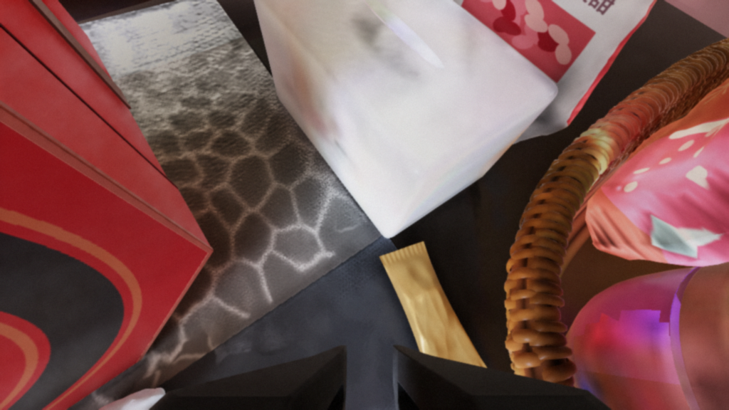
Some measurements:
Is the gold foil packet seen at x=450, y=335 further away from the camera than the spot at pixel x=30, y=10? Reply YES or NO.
YES.

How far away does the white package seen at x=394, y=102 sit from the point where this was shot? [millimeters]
Close to 131 mm.

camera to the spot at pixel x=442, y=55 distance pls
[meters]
The camera is 0.149 m from the spot at pixel x=442, y=55.

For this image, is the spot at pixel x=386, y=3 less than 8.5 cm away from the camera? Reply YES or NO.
NO.

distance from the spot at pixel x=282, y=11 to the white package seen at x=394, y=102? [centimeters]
Estimated: 8.8 cm.

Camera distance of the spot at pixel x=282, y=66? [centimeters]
Looks like 19.0 cm.

